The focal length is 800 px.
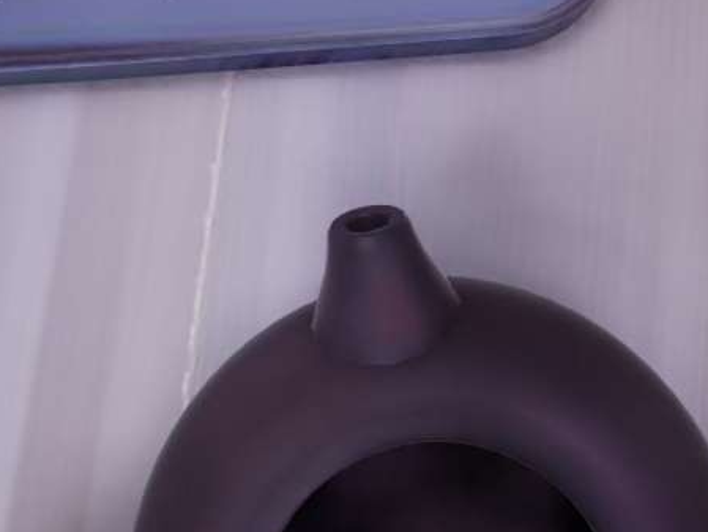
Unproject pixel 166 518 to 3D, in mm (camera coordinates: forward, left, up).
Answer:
(94, 22, -29)

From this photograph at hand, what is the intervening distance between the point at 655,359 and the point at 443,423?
65 mm

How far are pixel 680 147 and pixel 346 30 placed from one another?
6.3 cm

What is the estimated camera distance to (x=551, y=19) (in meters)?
0.14

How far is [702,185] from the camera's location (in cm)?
13.8

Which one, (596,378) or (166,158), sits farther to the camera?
(166,158)

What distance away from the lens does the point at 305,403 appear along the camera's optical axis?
91 millimetres

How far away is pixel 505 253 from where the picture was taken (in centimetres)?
14.0

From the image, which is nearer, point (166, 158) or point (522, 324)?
point (522, 324)

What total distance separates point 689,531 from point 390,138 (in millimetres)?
83

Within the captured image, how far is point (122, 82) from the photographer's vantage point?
149 mm

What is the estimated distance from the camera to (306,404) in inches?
3.56

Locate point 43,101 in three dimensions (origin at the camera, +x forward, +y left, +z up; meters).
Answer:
(0.150, 0.057, 0.030)

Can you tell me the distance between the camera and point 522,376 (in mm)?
89

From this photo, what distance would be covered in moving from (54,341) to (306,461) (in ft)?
0.25

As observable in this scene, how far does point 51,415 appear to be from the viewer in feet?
0.47

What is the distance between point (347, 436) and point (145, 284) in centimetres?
7.0

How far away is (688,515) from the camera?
8.7cm

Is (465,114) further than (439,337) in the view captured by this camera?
Yes

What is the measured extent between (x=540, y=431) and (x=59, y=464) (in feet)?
0.30

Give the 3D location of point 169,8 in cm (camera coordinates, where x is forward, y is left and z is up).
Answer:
(14.4, 3.3, 4.6)
